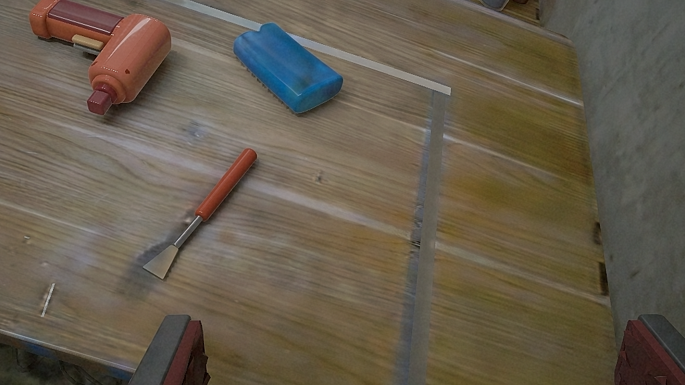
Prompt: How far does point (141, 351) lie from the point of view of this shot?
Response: 46.5 cm.

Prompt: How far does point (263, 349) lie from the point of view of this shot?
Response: 49.3 cm.

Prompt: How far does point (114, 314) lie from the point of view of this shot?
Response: 47.7 cm.

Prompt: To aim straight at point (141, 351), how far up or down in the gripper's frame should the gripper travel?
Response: Down by 22.3 cm.

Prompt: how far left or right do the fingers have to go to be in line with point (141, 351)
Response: Left by 18.0 cm.

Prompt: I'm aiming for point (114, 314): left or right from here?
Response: Left.

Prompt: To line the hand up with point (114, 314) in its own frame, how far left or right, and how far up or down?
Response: Left by 20.8 cm / down by 20.2 cm.

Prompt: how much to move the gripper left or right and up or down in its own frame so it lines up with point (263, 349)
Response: Left by 8.4 cm / down by 24.0 cm.

